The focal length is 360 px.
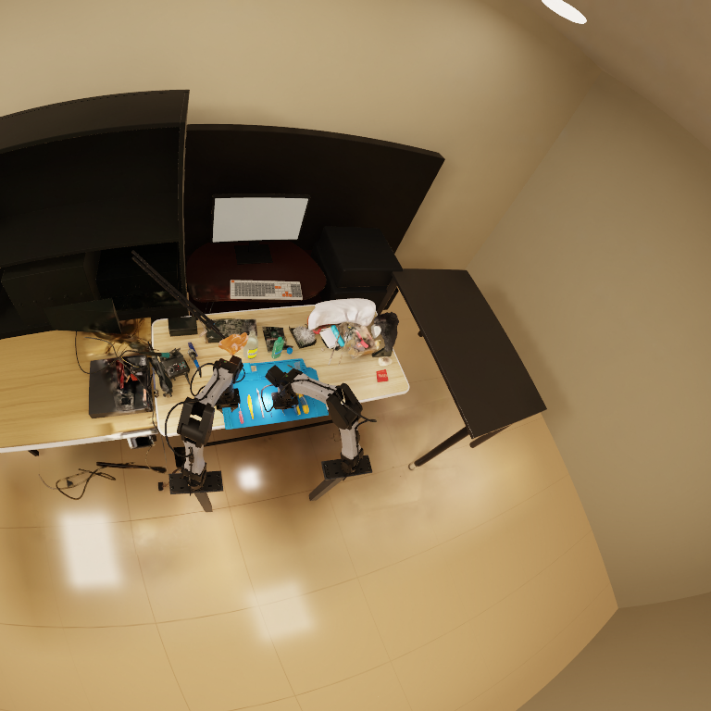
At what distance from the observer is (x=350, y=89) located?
65.30 inches

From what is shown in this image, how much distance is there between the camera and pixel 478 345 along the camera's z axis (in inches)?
81.81

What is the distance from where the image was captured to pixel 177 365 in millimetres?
1398

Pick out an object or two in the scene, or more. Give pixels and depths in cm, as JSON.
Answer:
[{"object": "white cloth", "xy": [327, 314], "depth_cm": 176.5}, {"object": "keyboard", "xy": [246, 291], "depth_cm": 187.0}, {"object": "black bag", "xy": [388, 335], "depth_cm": 186.5}]

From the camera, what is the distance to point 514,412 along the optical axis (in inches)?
74.08

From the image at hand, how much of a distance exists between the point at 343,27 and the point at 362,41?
14.4 centimetres

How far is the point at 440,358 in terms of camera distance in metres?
1.915

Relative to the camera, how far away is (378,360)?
70.81 inches

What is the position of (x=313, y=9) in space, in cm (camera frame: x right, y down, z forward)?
(-21.1, -172.8, 116.8)

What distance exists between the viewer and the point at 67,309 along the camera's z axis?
4.004ft

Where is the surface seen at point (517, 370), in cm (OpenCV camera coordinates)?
(101.6, 9.6, 207.9)

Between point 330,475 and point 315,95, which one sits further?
point 315,95

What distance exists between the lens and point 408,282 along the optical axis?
2184 mm

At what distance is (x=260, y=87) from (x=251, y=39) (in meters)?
0.297

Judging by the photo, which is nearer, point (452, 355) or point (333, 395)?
point (333, 395)

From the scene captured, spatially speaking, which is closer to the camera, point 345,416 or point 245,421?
point 345,416

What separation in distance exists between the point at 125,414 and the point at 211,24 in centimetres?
186.2

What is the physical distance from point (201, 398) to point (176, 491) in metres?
0.494
